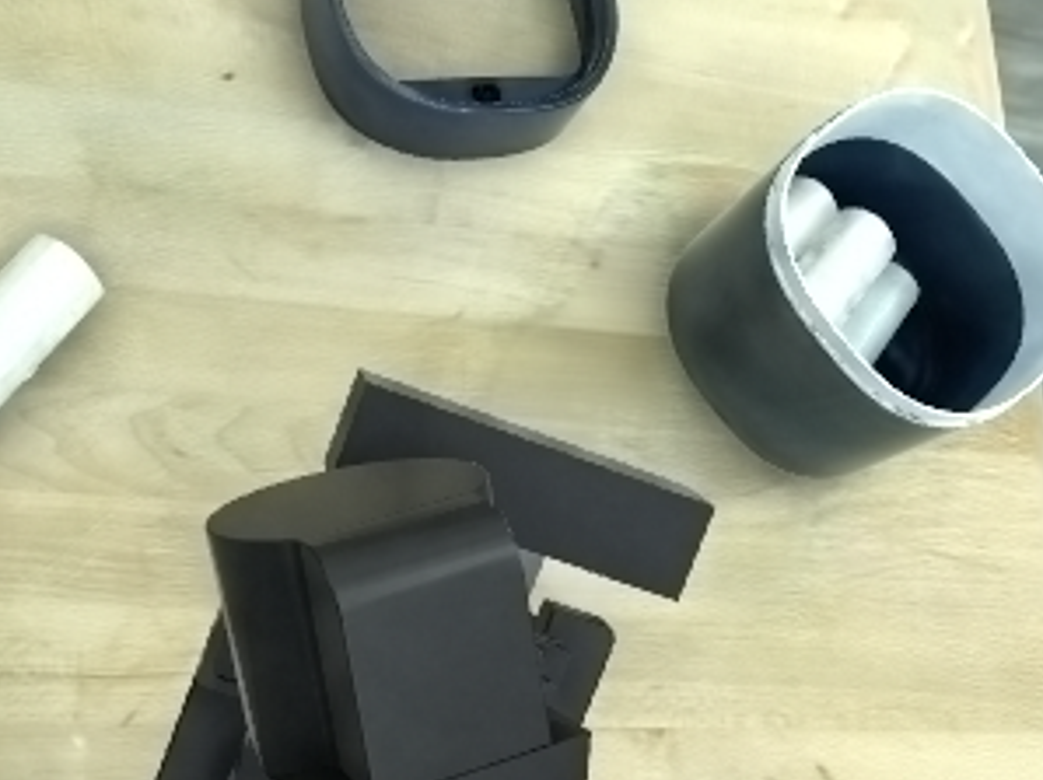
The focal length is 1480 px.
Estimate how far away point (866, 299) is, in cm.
65.8
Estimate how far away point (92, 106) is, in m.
0.61
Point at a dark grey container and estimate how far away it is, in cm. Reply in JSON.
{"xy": [729, 341], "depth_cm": 61.2}
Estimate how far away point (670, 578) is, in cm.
35.8
